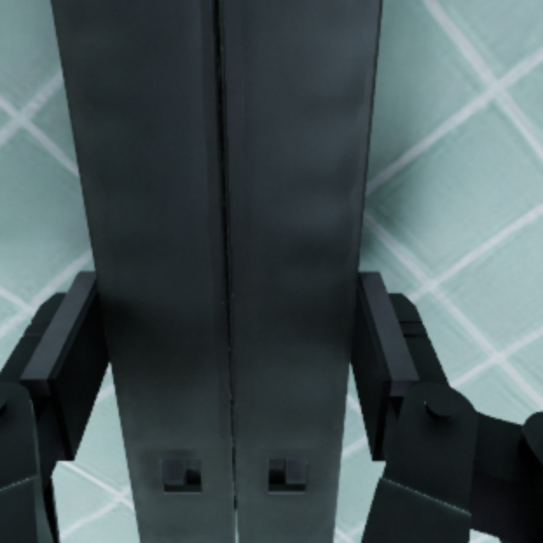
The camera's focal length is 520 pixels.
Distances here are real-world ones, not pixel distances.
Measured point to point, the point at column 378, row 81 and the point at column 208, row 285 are 6.5 cm apart.
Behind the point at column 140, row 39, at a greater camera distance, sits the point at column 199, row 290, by 3.3 cm.
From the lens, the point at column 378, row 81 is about 12.4 cm away.
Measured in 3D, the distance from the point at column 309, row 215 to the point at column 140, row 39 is 4.9 cm.
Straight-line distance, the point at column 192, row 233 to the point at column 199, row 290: 1.5 cm.
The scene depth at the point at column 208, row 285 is 12.0 cm.
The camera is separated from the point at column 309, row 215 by 11.0 cm.
